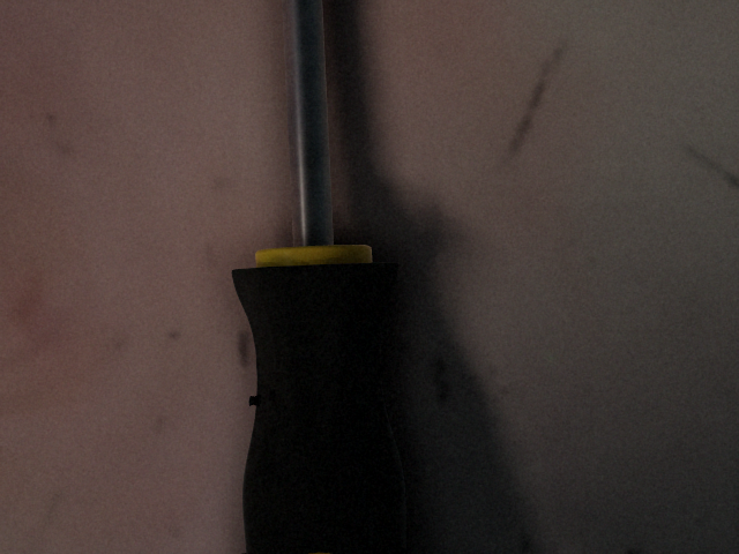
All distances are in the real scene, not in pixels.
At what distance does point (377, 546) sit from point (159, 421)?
36 millimetres

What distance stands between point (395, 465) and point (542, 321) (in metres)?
0.03

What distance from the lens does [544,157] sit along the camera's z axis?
11.1 cm

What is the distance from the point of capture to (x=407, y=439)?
0.11 metres

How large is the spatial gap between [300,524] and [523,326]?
3.9 centimetres

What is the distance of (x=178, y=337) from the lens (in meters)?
0.11

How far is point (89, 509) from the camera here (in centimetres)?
11.6

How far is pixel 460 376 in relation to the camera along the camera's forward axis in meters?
0.11

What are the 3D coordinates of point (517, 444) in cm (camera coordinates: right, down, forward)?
(2.0, 2.2, 11.4)

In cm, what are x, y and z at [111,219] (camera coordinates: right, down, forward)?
(-3.4, -0.8, 11.3)

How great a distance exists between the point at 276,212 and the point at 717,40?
0.06m

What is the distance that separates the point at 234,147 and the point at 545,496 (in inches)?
2.43

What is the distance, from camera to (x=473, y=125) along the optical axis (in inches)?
4.37

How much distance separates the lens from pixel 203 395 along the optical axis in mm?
114

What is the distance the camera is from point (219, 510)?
115mm

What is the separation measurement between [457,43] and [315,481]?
0.06 metres

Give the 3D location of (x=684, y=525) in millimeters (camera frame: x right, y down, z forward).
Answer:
(42, 33, 114)

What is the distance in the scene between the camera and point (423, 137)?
111mm
